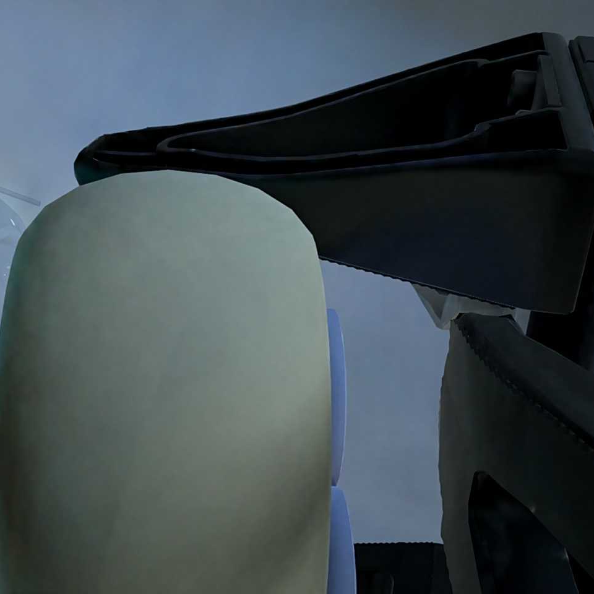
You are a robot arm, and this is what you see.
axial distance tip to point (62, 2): 14 inches
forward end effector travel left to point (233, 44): 13 inches
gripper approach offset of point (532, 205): 1 inch
